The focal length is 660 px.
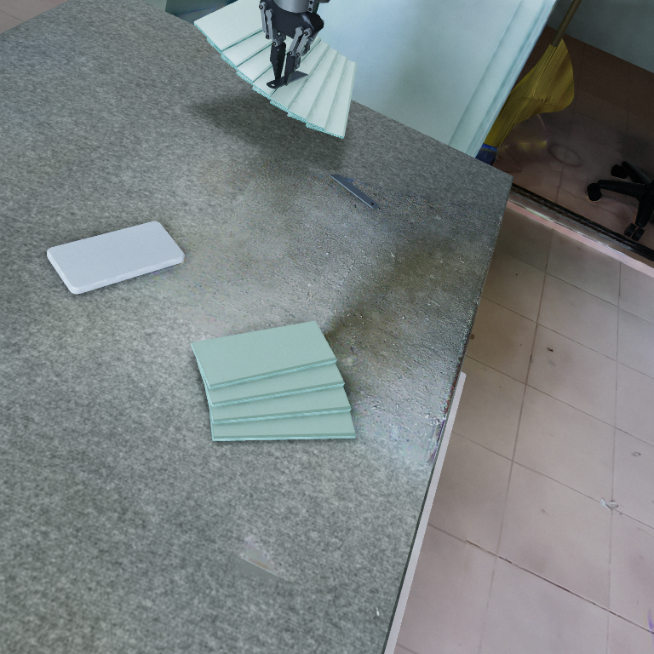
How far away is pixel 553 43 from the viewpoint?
206.8 centimetres

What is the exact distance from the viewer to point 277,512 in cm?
66.2

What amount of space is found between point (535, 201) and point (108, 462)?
2258 millimetres

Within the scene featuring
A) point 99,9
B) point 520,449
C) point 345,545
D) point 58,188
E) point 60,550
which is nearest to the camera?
point 60,550

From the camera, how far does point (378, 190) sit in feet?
3.539

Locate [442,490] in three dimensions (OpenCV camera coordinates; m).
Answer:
(0.285, 0.405, 1.628)

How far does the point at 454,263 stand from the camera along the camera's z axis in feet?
3.318

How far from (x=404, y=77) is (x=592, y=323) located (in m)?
1.046

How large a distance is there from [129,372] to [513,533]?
120.4 cm

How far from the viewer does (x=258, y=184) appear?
99.6cm

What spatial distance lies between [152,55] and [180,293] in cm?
55.4

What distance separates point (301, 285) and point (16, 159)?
415 millimetres

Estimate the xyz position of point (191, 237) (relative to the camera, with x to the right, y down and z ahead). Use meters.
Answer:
(-0.181, -0.120, 0.881)

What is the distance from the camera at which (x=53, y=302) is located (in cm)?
74.7

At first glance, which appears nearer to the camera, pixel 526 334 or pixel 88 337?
pixel 88 337

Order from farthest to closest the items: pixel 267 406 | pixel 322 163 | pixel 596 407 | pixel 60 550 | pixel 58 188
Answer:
pixel 596 407, pixel 322 163, pixel 58 188, pixel 267 406, pixel 60 550

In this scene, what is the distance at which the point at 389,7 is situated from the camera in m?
1.763

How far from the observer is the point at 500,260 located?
2.325m

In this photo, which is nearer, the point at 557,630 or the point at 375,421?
the point at 375,421

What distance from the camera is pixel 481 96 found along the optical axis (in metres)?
1.845

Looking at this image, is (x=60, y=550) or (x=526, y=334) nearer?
(x=60, y=550)

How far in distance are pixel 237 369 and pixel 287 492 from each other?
0.490 feet

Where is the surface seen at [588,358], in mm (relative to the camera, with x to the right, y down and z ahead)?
(842, 100, 2120)
